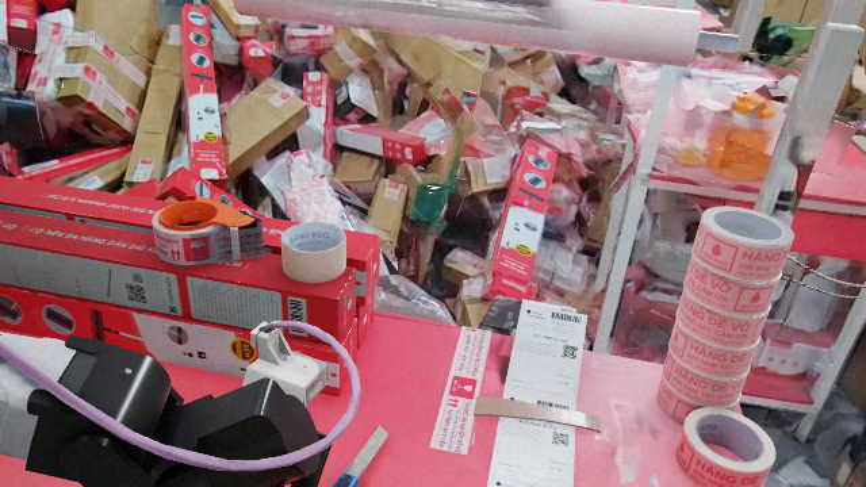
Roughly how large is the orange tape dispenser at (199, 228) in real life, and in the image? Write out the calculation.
True size ≈ 13.9 cm
Edge pixels: (154, 233), (262, 222)
Size in the image = √((262 − 154)² + (233 − 222)²) = 109 px
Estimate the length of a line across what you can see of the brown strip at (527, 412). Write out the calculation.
True size ≈ 17.2 cm
Edge pixels: (475, 405), (600, 422)
Size in the image = √((600 − 475)² + (422 − 405)²) = 126 px
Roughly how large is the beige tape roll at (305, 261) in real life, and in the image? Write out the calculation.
True size ≈ 8.4 cm
Edge pixels: (281, 252), (346, 252)
Size in the image = 346 − 281 = 65 px
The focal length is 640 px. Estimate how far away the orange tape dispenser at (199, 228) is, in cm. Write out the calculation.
Distance = focal length × true size ÷ size in the image = 640 × 13.9 ÷ 109 = 81.6 cm
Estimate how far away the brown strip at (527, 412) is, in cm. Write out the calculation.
Distance = focal length × true size ÷ size in the image = 640 × 17.2 ÷ 126 = 87.4 cm
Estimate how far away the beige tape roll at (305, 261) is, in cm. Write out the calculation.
Distance = focal length × true size ÷ size in the image = 640 × 8.4 ÷ 65 = 82.7 cm
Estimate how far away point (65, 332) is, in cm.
93.2
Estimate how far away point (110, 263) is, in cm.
85.8
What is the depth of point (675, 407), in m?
0.867
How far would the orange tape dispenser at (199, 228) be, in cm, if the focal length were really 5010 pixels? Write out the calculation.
Distance = focal length × true size ÷ size in the image = 5010 × 13.9 ÷ 109 = 638.9 cm
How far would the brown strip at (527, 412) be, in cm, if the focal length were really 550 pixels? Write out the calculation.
Distance = focal length × true size ÷ size in the image = 550 × 17.2 ÷ 126 = 75.1 cm
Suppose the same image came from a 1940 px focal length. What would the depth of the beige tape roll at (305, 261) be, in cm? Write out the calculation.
Distance = focal length × true size ÷ size in the image = 1940 × 8.4 ÷ 65 = 250.7 cm
